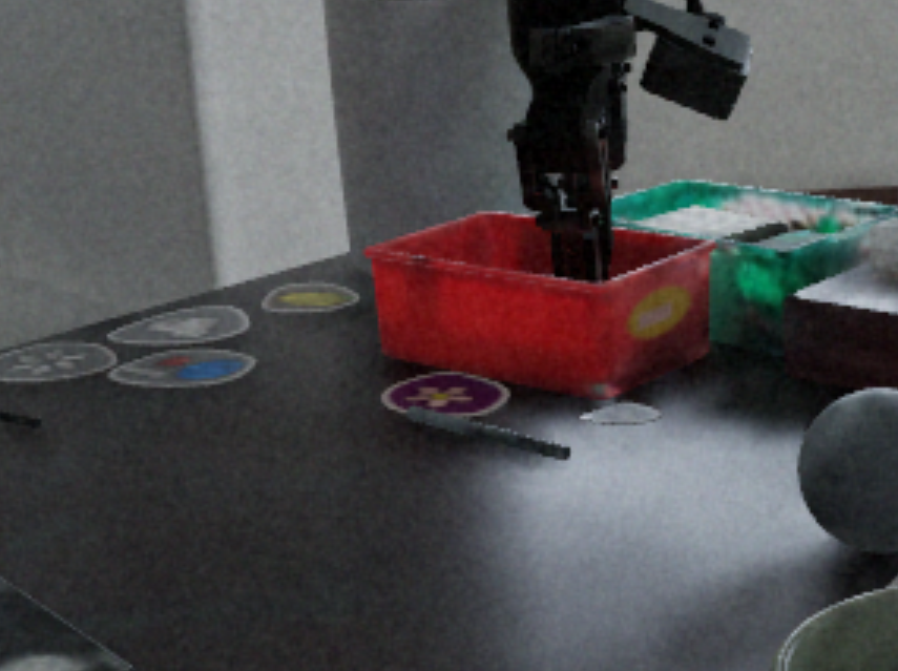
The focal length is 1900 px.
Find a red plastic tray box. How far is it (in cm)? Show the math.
Position in the image: (527, 319)
Edge pixels: (375, 283), (708, 326)
Size in pixels = sqrt((708 - 375)**2 + (326 - 283)**2) = 336 px
Real size ~ 15.8 cm
Depth = focal length * real size / size in pixels = 1900 * 15.8 / 336 = 89.3 cm
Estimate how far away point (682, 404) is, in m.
0.825
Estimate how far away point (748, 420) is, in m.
0.800
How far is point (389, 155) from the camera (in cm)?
102.0
